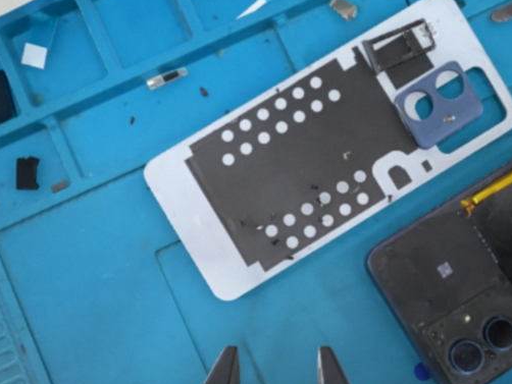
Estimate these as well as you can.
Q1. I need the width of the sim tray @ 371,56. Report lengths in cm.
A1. The sim tray @ 371,56: about 1.5 cm.

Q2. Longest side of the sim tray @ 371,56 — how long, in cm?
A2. That's around 3.2 cm.

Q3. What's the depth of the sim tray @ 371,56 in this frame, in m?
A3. About 0.207 m from the camera.

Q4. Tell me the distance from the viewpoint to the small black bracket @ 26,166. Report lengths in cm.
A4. Its depth is about 20.6 cm.

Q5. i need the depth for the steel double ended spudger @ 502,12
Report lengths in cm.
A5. It's 21.5 cm away.

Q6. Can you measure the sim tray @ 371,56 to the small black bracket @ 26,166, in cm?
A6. It's about 16.1 cm.

